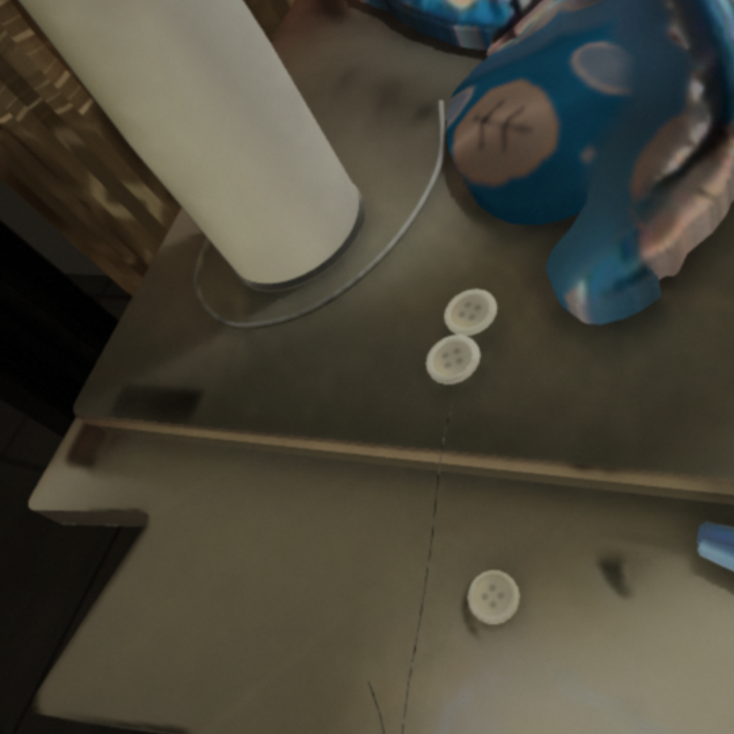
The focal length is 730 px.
Query: the depth at the white cylinder at x=271, y=195? (Unit: cm) Answer in a sentence.
Result: The depth at the white cylinder at x=271, y=195 is 21.9 cm.
Query: the depth at the single white button at x=490, y=592? (Unit: cm) Answer in a sentence.
Result: The depth at the single white button at x=490, y=592 is 18.3 cm.
Query: the depth at the thin grey cord at x=332, y=297? (Unit: cm) Answer in a sentence.
Result: The depth at the thin grey cord at x=332, y=297 is 23.5 cm.
